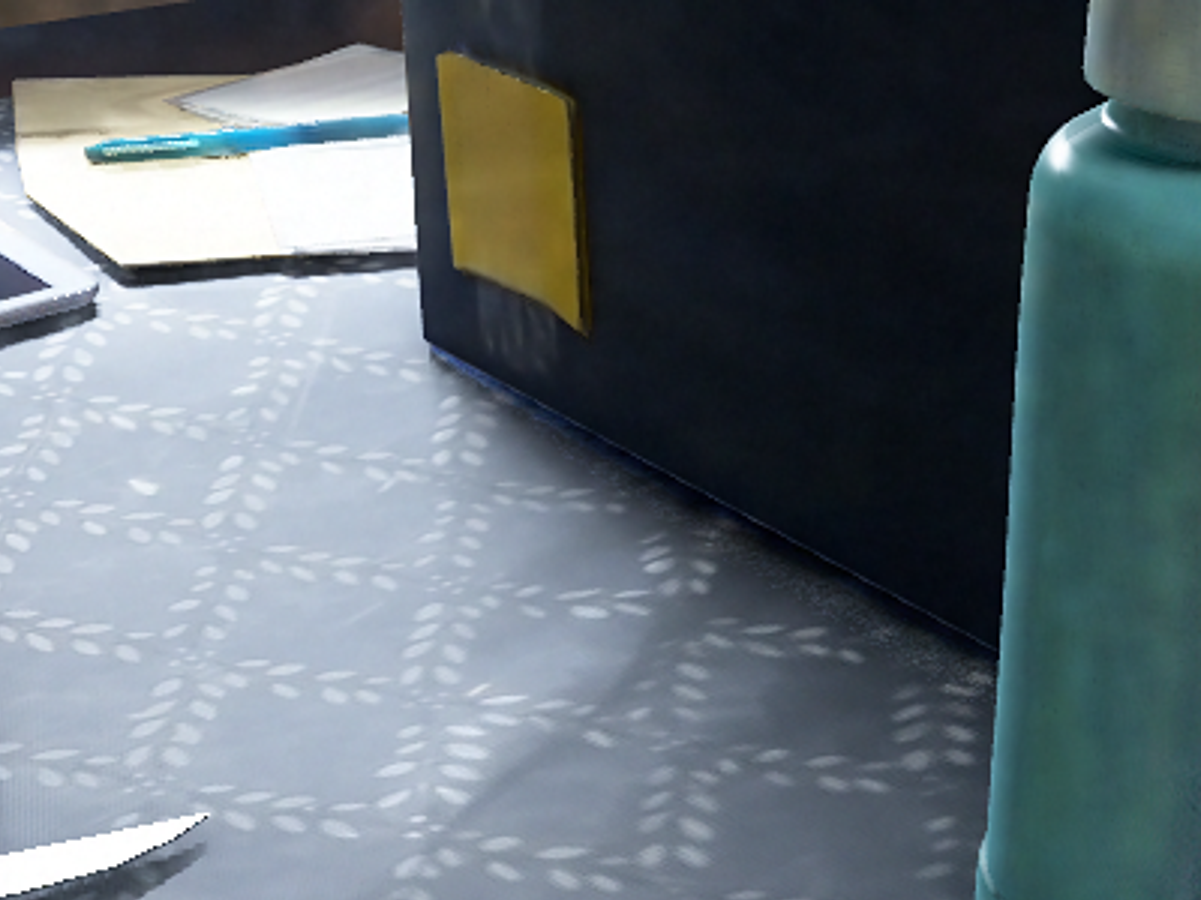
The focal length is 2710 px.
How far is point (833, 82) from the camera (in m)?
0.737
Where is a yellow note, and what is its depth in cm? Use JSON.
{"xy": [511, 184], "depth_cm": 87.6}
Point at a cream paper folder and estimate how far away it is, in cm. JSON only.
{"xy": [151, 193], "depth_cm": 106.6}
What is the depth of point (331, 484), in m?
0.874
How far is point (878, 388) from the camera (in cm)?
76.4
